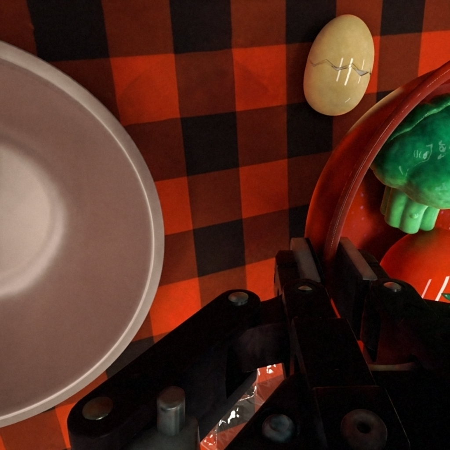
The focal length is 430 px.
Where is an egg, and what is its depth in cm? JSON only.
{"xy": [337, 50], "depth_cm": 27.5}
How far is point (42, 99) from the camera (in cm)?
21.3
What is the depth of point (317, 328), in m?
0.096
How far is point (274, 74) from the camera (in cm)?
30.6
